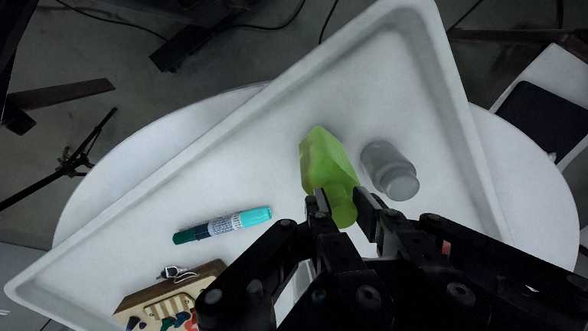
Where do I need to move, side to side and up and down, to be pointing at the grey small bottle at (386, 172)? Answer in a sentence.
The sideways and vertical offset from the gripper's axis to the grey small bottle at (386, 172) is 5.9 cm to the right and 0.1 cm up.
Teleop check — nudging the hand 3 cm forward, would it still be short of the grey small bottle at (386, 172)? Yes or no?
yes
